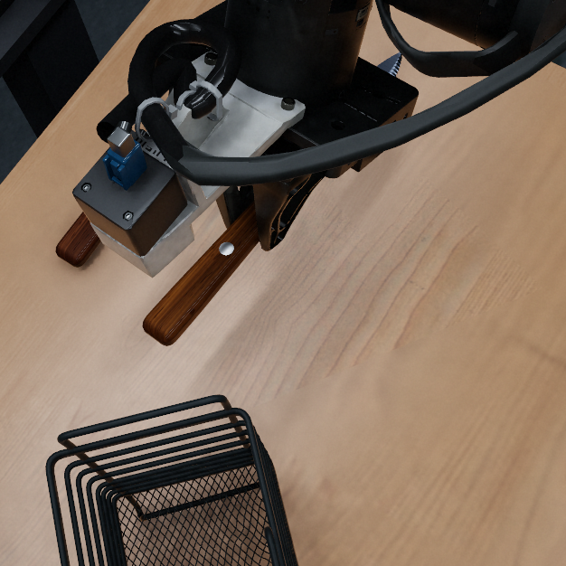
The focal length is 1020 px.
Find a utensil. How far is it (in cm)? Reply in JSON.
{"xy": [187, 300], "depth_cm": 47.9}
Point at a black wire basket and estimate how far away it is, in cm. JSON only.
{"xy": [275, 510], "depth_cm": 39.7}
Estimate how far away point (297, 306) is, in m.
0.542
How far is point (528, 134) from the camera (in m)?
0.560
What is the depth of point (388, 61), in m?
0.529
